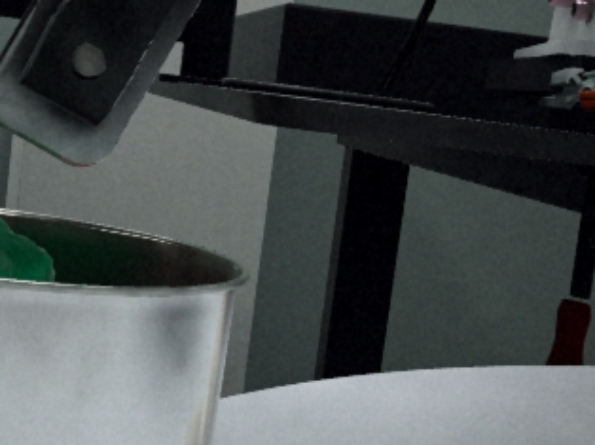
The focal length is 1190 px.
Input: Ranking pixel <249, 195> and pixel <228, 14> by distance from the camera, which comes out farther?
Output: Pixel <249, 195>
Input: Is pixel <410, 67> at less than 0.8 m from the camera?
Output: No
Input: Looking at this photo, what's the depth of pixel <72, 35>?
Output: 0.180 m
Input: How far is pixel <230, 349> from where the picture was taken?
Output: 2.102 m
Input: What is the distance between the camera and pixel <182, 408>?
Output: 0.200 m
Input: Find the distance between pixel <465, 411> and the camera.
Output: 0.427 m
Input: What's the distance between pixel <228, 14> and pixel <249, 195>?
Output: 1.169 m
